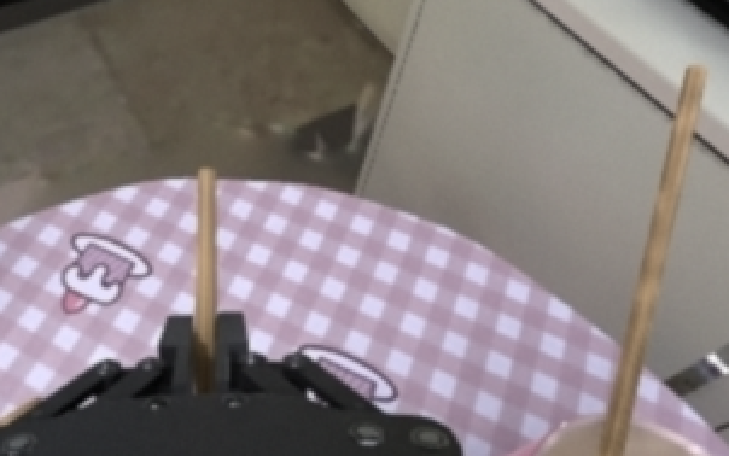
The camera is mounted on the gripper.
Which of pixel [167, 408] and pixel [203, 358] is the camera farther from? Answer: pixel [203, 358]
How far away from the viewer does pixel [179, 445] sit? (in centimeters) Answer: approximately 10.7cm
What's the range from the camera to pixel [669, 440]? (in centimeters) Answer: approximately 26.8cm
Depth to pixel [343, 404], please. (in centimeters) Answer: approximately 13.4cm
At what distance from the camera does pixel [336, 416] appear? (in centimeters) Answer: approximately 12.0cm
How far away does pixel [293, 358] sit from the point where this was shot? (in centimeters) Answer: approximately 14.7cm
